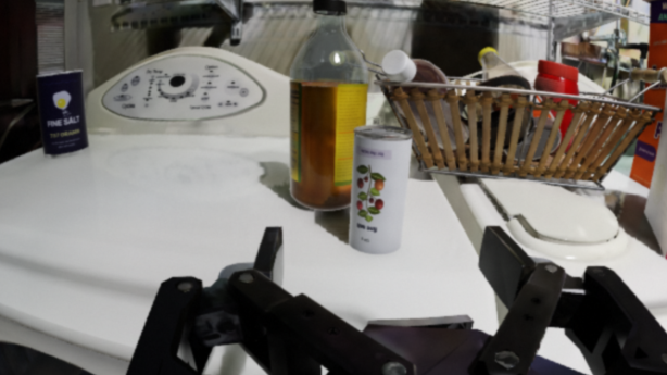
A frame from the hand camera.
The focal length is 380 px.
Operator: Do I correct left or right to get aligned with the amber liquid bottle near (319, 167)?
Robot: left
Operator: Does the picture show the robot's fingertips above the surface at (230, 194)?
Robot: no
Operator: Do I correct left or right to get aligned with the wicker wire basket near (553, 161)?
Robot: right
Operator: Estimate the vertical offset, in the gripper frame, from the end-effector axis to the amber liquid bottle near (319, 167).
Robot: down: 0.5 inches
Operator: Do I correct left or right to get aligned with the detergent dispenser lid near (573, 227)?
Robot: right
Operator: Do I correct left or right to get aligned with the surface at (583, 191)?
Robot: right
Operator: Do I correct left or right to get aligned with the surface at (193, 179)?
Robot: left
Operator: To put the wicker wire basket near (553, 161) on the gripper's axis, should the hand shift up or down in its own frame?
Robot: down
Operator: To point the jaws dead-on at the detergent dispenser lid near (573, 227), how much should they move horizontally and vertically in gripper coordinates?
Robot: right: 7.3 inches, then down: 1.8 inches
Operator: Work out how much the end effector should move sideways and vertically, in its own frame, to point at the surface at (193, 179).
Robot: left: 7.0 inches, then down: 2.0 inches
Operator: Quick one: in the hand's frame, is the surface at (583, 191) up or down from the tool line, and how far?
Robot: down: 2.2 inches
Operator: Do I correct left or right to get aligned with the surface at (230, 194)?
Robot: left
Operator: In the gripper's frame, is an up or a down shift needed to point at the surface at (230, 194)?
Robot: down
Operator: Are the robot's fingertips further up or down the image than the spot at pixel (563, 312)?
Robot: up
